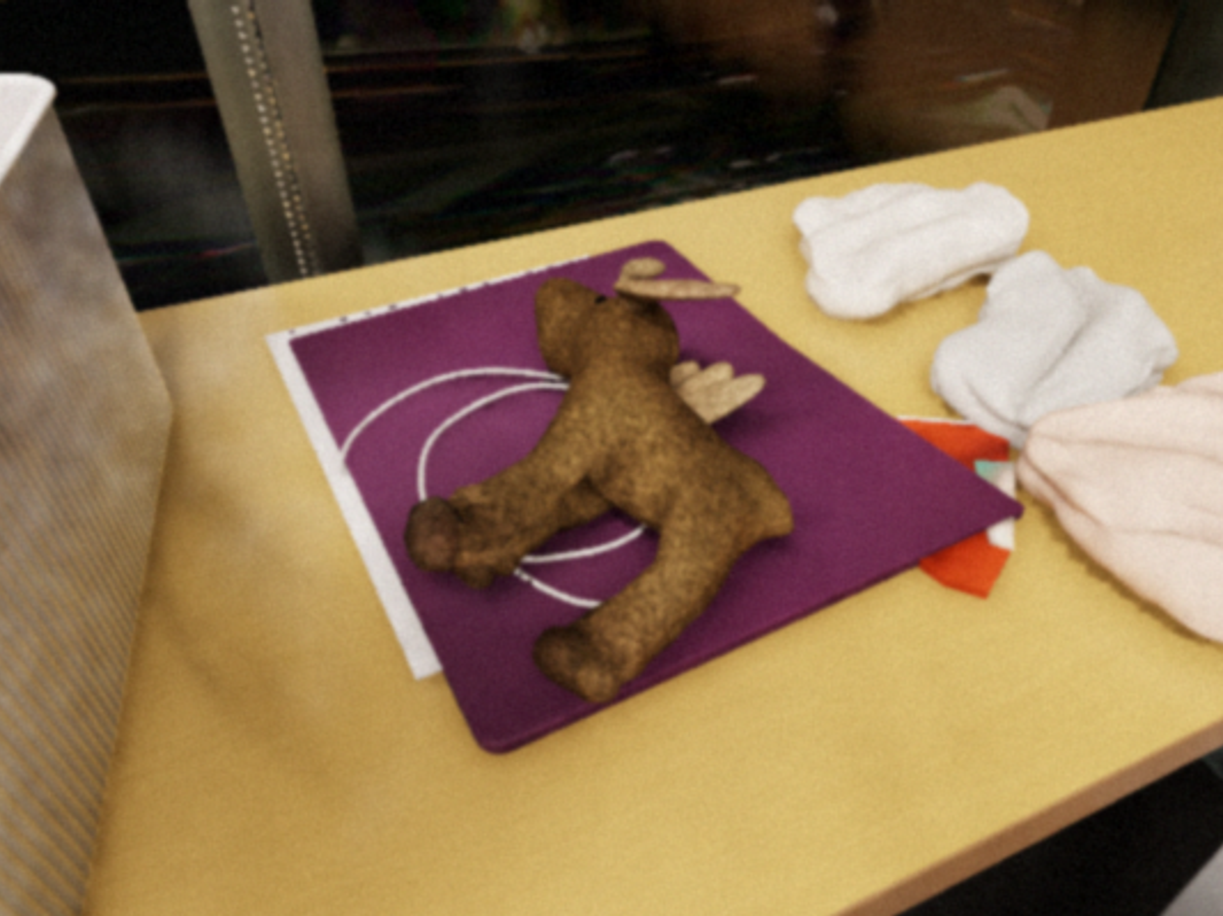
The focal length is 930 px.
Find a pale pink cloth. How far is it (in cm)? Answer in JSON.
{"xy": [1182, 519], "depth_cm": 37.1}
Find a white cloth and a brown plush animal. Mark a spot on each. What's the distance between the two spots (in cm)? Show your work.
White cloth: at (873, 226), depth ≈ 55.9 cm
Brown plush animal: at (650, 402), depth ≈ 37.8 cm
Offset across the image ≈ 17.9 cm
Depth offset = 55.9 - 37.8 = 18.1 cm
Straight-line distance = √(offset across the image² + depth offset²) = √(17.9² + 18.1²) = 25.5 cm
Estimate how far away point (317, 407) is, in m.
0.468
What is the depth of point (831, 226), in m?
0.566
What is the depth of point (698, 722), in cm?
34.0
